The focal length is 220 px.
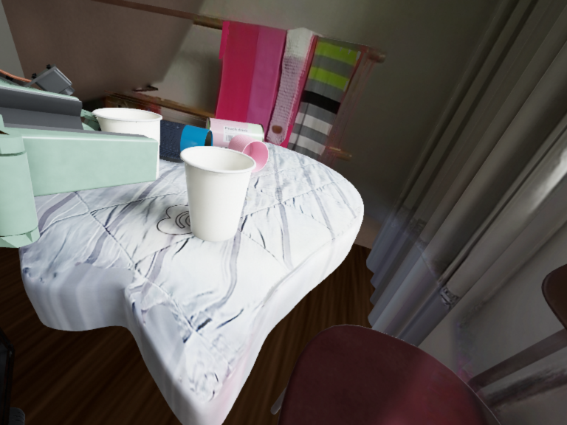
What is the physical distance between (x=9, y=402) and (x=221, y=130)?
71.4cm

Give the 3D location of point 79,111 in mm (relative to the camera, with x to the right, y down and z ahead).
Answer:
(-152, -69, 134)

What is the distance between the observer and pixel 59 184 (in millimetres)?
76

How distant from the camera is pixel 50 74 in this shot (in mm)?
190

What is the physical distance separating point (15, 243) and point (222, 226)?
0.16m

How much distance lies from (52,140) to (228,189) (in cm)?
13.0

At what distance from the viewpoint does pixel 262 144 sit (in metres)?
0.44

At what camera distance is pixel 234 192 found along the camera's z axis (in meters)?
0.20

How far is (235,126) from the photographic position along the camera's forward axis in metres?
0.50

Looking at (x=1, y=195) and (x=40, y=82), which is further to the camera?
(x=40, y=82)

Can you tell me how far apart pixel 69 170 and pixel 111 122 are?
223mm

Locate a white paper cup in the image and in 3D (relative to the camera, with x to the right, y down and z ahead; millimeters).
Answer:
[220, 210], at (-80, -2, 207)

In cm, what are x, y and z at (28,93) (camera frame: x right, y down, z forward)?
(-15.8, -6.9, 11.0)

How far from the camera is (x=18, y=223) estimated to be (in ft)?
0.18

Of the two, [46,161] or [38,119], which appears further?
[38,119]

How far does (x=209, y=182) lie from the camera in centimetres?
18.8

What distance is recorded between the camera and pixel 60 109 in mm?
126

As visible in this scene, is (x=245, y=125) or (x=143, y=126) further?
(x=245, y=125)
